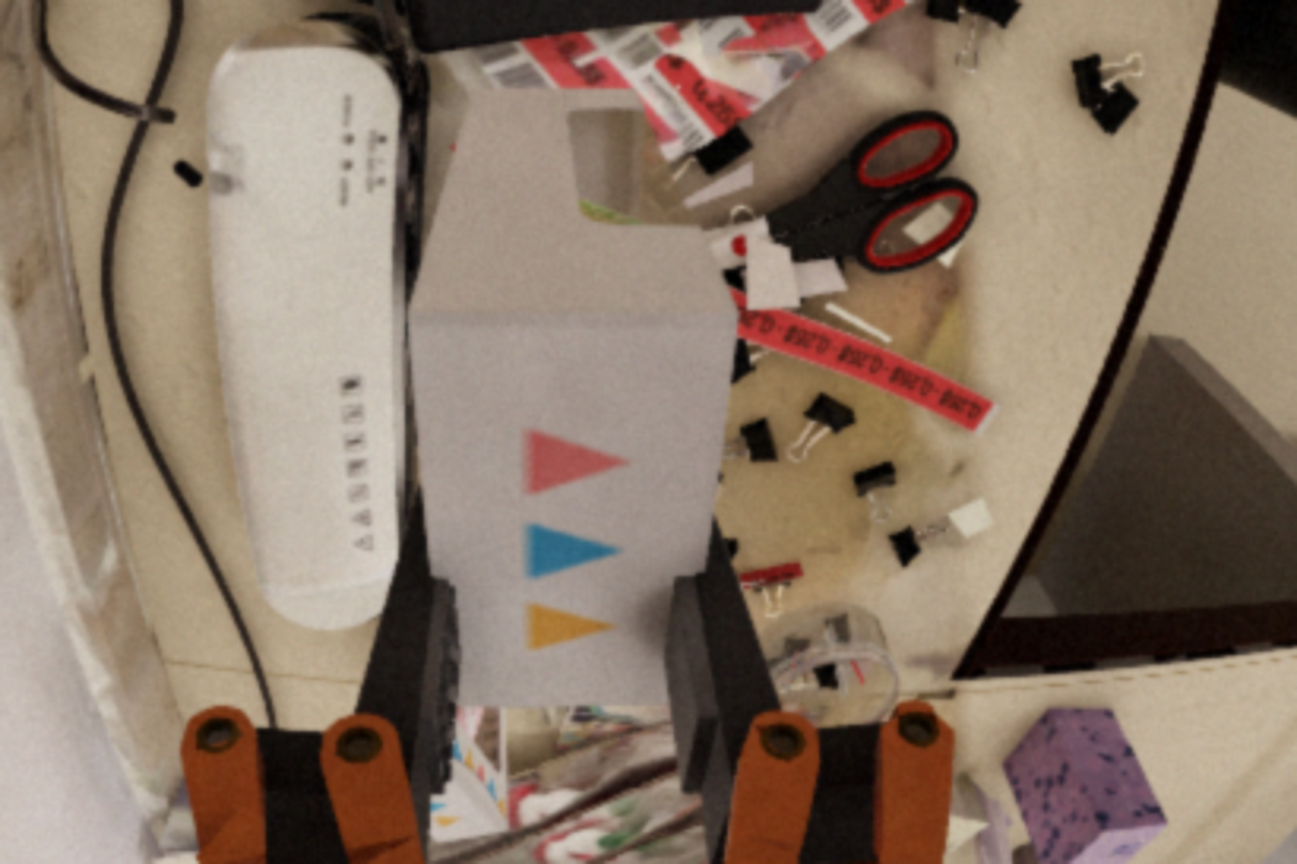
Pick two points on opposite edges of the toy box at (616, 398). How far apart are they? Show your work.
Physical size ≈ 4.3 cm
Opposite edges: (415, 398), (726, 398)
Size in pixels = 726 - 415 = 311 px
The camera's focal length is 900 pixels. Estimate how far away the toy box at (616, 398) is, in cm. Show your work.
Depth = focal length · physical size / size in pixels = 900 · 4.3 / 311 = 12.4 cm
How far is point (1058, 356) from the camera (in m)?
0.465
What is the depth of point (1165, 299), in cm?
130.4
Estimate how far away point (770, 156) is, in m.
0.405
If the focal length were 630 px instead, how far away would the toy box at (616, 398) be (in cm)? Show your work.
Depth = focal length · physical size / size in pixels = 630 · 4.3 / 311 = 8.7 cm
